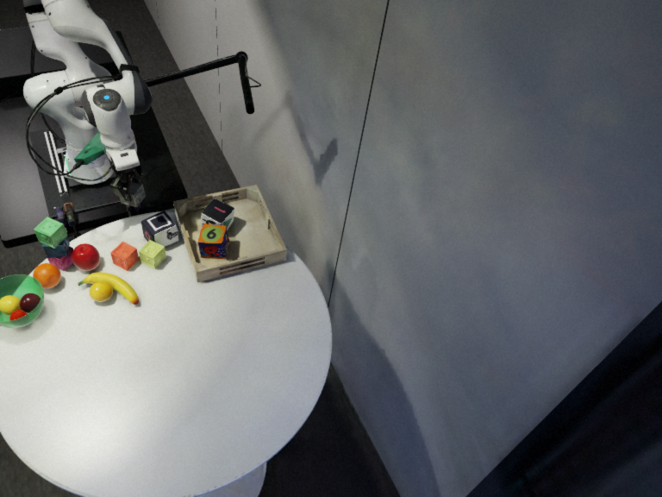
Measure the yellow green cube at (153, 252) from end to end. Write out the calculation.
Actual size ≈ 7.9 cm
Edges: (143, 263), (161, 245)
Apparent size = √((161 - 143)² + (263 - 245)²) = 25 px
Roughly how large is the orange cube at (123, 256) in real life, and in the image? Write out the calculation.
Actual size ≈ 7.9 cm
Edges: (116, 264), (134, 246)
Apparent size = √((134 - 116)² + (264 - 246)²) = 25 px
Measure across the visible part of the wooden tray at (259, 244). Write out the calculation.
Actual size ≈ 28.4 cm
Edges: (184, 242), (273, 219)
Apparent size = √((273 - 184)² + (242 - 219)²) = 92 px
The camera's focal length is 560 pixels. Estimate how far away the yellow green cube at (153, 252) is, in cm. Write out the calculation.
Depth = focal length × actual size / apparent size = 560 × 7.9 / 25 = 177.0 cm
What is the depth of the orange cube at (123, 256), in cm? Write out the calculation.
Depth = focal length × actual size / apparent size = 560 × 7.9 / 25 = 177.0 cm
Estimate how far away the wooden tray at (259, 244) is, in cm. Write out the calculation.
Depth = focal length × actual size / apparent size = 560 × 28.4 / 92 = 172.9 cm
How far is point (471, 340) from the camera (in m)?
1.54
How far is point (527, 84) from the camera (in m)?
1.10
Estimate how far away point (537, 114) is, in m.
1.10
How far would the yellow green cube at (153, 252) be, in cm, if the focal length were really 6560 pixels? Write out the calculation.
Depth = focal length × actual size / apparent size = 6560 × 7.9 / 25 = 2073.0 cm
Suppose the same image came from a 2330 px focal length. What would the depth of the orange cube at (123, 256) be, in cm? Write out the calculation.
Depth = focal length × actual size / apparent size = 2330 × 7.9 / 25 = 736.3 cm
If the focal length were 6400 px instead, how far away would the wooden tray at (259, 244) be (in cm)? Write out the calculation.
Depth = focal length × actual size / apparent size = 6400 × 28.4 / 92 = 1975.7 cm
